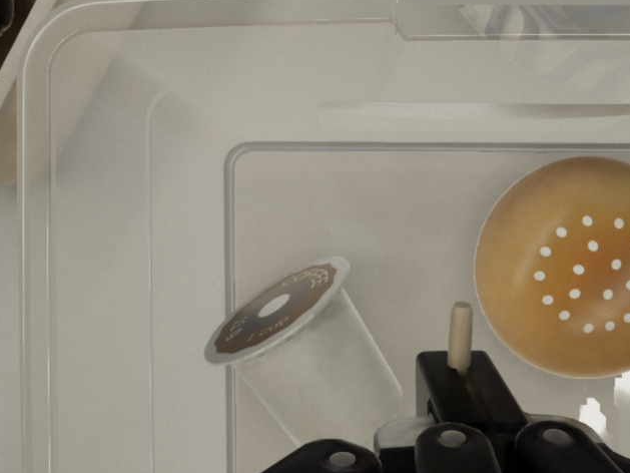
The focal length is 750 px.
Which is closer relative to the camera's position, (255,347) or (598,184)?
(255,347)

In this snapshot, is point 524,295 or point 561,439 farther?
point 524,295

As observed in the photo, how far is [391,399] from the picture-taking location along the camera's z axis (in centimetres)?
22.3

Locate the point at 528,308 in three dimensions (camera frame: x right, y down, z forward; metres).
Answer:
(0.065, 0.022, 0.229)

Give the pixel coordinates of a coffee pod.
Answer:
(286, 369)

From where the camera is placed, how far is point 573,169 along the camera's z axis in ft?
0.760

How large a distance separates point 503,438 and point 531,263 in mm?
106

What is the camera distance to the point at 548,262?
0.738 feet

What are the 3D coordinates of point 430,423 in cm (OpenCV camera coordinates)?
(2.1, 3.4, 13.6)

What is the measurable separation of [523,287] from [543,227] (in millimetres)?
19

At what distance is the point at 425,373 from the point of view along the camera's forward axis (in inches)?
6.02

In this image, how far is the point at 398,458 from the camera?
0.126 metres

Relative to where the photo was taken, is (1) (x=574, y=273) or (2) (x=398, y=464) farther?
(1) (x=574, y=273)

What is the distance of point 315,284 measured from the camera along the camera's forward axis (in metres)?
0.221

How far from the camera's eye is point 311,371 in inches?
8.23

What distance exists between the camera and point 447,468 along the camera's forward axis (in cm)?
11.2

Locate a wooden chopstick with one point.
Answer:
(465,318)

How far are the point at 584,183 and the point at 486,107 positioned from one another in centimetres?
5.3

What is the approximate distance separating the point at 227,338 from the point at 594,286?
11.0cm
